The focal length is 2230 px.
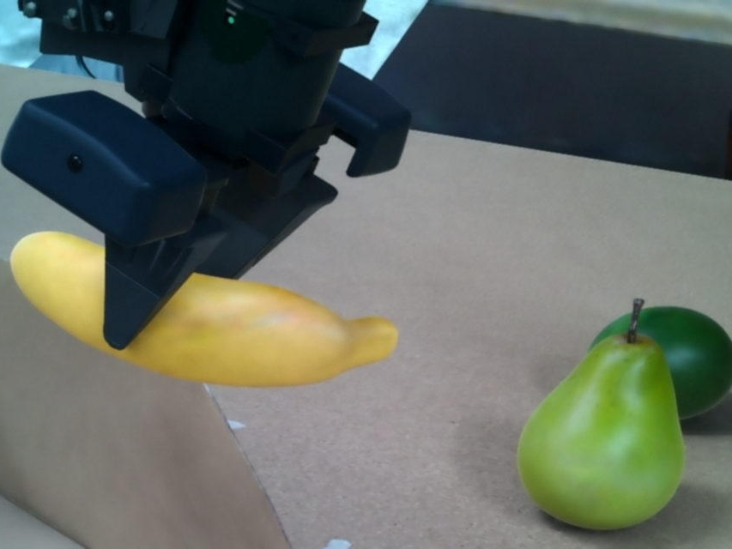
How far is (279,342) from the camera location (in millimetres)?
801

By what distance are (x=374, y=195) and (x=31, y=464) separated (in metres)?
0.50

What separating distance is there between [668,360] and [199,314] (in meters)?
0.38

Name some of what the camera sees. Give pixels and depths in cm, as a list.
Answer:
- green pear [624,384]: 100.6 cm
- yellow banana [208,312]: 79.9 cm

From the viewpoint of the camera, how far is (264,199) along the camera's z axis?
0.82m

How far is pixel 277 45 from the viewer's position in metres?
0.76

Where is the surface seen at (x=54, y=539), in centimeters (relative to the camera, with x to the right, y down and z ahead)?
(-13.8, 11.8, 98.9)

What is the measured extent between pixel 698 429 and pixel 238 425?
0.23m

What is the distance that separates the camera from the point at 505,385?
117.7 cm

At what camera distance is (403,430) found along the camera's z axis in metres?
1.12

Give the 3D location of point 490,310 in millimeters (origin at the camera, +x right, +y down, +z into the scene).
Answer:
(71, 21, 1274)

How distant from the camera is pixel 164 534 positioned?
36.89 inches

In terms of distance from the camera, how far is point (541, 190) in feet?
4.85

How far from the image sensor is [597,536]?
1022mm

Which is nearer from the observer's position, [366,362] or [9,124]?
[366,362]

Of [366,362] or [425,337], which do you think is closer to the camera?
[366,362]

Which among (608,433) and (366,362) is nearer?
(366,362)

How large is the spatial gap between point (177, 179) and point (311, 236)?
25.83 inches
